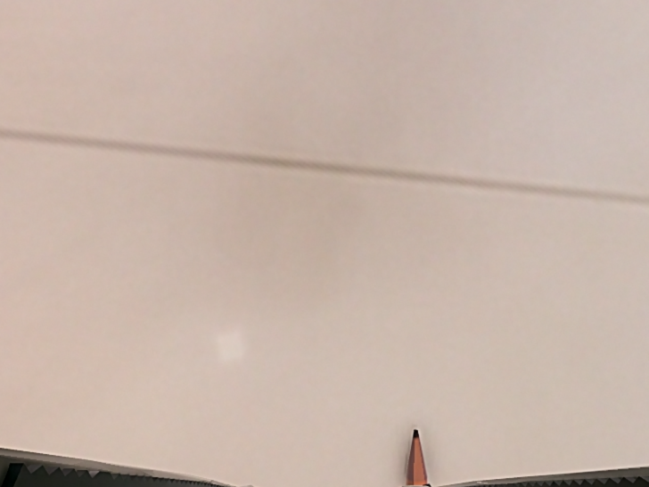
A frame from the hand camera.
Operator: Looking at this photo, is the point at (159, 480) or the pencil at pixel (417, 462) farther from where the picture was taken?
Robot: The pencil at pixel (417, 462)
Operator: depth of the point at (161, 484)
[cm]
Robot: About 3.1 centimetres
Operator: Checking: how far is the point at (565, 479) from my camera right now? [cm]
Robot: About 3.3 centimetres
